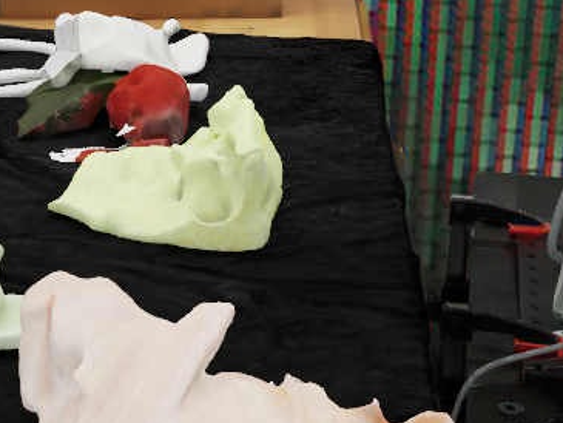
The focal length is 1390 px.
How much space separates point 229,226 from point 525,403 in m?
0.272

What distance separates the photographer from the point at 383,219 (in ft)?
3.910

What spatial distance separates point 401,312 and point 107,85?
0.440m

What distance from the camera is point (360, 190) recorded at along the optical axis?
1.241 meters

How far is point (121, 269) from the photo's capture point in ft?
3.557

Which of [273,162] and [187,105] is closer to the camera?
[273,162]

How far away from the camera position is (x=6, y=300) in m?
0.995

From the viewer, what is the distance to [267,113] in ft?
4.635

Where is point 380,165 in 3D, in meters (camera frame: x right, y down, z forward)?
(0.093, -0.043, 1.301)

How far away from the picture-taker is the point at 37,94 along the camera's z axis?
136.3 cm

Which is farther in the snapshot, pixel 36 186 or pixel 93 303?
pixel 36 186

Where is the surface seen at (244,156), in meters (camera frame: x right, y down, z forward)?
(-0.029, -0.043, 1.101)

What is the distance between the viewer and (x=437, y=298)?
136.9cm

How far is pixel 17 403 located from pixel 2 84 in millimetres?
613

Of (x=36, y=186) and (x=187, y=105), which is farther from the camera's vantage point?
(x=187, y=105)

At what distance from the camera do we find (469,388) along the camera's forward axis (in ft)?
3.584

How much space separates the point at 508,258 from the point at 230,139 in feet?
1.094
